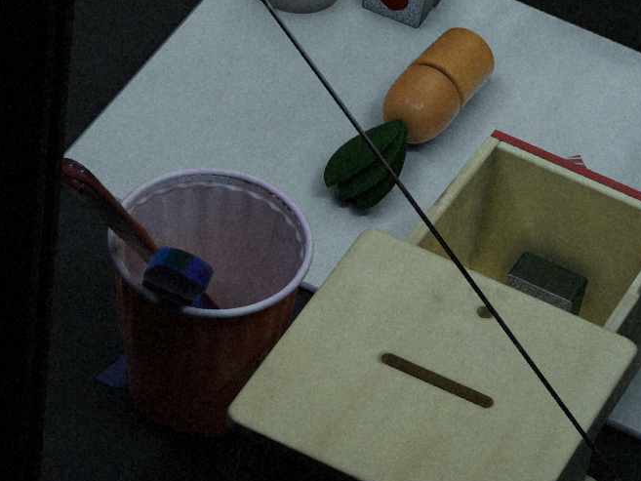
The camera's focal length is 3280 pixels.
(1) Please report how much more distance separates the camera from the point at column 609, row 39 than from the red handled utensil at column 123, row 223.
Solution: 0.3 m
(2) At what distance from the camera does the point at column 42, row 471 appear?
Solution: 1.6 m
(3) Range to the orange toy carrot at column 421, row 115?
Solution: 1.8 m
